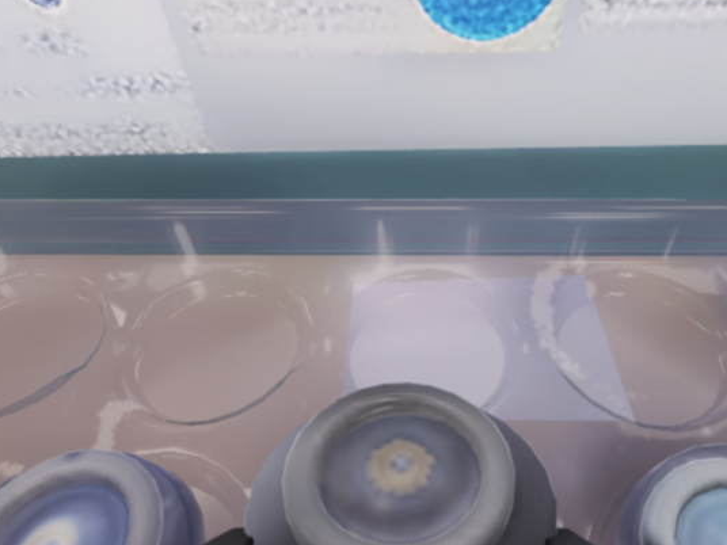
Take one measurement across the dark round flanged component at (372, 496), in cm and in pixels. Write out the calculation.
Physical span: about 3.9 cm
Endpoints: (249, 496), (555, 496)
Span in the image = 555 - 249 = 306 px
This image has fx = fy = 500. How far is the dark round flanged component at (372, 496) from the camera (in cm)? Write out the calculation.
Distance = focal length * physical span / span in the image = 500 * 3.9 / 306 = 6.4 cm
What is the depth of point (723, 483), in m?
0.077
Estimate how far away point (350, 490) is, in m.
0.063
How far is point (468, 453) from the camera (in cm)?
6.8
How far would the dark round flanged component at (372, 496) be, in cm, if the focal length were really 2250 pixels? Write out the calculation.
Distance = focal length * physical span / span in the image = 2250 * 3.9 / 306 = 28.7 cm
